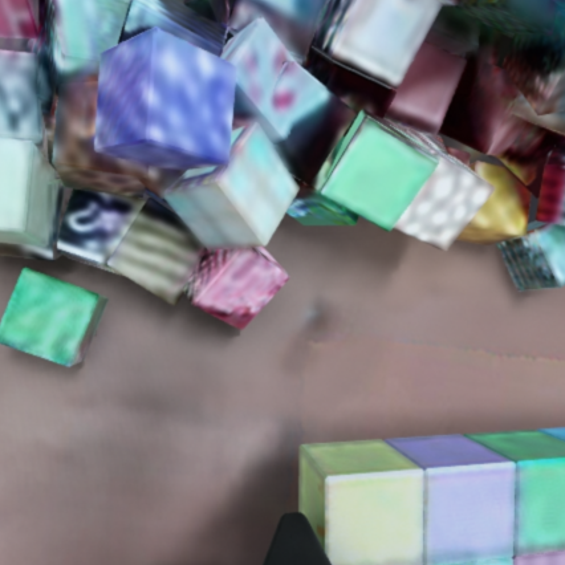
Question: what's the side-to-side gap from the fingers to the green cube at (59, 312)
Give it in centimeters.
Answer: 6.0 left

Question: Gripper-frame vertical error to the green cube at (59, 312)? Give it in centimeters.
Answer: 3.6 up

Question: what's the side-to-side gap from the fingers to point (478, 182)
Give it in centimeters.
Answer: 4.6 right

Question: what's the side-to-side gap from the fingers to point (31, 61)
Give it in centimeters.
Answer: 5.9 left

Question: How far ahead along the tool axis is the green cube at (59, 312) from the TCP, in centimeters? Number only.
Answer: 3.7

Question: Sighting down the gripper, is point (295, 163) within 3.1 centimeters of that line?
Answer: No

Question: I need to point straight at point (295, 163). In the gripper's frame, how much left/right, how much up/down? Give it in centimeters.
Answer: 0.1 right, 7.2 up

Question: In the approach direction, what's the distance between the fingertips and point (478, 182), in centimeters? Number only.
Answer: 4.5

